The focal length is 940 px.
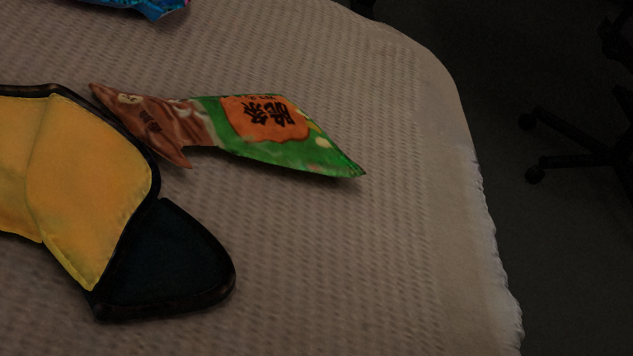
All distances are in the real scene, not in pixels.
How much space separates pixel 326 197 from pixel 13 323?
31.1cm

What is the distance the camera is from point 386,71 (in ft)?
3.395

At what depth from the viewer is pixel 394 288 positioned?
70.6 cm

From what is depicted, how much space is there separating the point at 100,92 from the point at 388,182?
0.864ft

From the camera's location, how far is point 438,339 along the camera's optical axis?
67.9 centimetres

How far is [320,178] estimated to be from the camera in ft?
2.588

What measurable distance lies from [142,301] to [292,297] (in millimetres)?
116

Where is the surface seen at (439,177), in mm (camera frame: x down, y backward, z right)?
(0, -885, 116)

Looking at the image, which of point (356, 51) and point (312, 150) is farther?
point (356, 51)

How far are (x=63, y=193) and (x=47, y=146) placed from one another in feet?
0.153

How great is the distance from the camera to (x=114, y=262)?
0.571 metres

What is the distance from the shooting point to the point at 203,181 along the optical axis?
27.99 inches

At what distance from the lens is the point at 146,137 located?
69.9 cm

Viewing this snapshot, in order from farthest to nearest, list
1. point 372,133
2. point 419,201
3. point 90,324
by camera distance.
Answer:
point 372,133
point 419,201
point 90,324

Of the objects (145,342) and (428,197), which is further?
(428,197)

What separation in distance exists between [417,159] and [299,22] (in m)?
0.240

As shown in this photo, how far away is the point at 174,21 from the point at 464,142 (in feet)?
1.042

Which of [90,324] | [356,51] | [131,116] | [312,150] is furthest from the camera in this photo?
[356,51]

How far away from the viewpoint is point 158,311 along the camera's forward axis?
56.7 centimetres

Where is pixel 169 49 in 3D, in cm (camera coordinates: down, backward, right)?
(-11.7, -85.8, -13.4)

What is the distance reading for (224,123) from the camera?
0.753 m

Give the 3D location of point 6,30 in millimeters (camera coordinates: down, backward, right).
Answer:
(-119, -762, -251)

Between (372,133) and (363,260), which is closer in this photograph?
(363,260)
